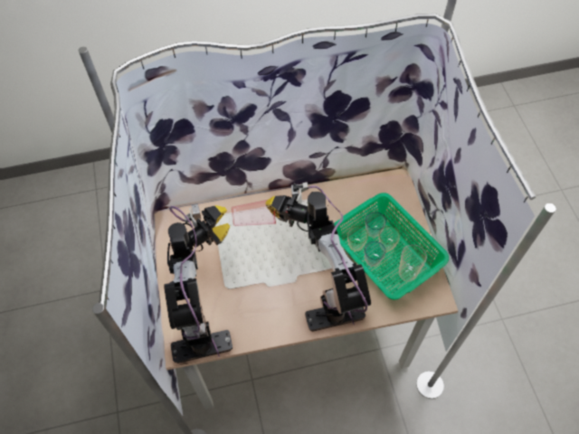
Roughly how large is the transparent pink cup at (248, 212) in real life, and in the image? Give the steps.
Physical size ≈ 14.1 cm
Opposite edges: (231, 214), (275, 211)
Apparent size = √((275 − 231)² + (214 − 211)²) = 44 px
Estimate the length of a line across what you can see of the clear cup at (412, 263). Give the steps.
Physical size ≈ 7.8 cm
Opposite edges: (400, 261), (423, 265)
Apparent size = √((423 − 400)² + (265 − 261)²) = 23 px
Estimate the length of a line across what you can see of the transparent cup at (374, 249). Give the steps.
Physical size ≈ 8.9 cm
Opposite edges: (374, 241), (374, 266)
Apparent size = 266 − 241 = 25 px
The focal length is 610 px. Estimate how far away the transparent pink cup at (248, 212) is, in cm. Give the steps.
Depth = focal length × physical size / apparent size = 610 × 14.1 / 44 = 195.5 cm
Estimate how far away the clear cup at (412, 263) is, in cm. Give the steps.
Depth = focal length × physical size / apparent size = 610 × 7.8 / 23 = 206.9 cm
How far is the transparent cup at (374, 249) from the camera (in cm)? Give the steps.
Depth = focal length × physical size / apparent size = 610 × 8.9 / 25 = 217.2 cm
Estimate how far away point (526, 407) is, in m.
2.67
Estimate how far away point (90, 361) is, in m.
2.80
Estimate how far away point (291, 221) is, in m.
1.99
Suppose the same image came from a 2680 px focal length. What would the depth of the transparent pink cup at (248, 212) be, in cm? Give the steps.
Depth = focal length × physical size / apparent size = 2680 × 14.1 / 44 = 858.8 cm
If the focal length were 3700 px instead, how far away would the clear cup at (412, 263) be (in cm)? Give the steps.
Depth = focal length × physical size / apparent size = 3700 × 7.8 / 23 = 1254.8 cm
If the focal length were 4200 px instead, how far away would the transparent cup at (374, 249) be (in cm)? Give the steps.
Depth = focal length × physical size / apparent size = 4200 × 8.9 / 25 = 1495.2 cm
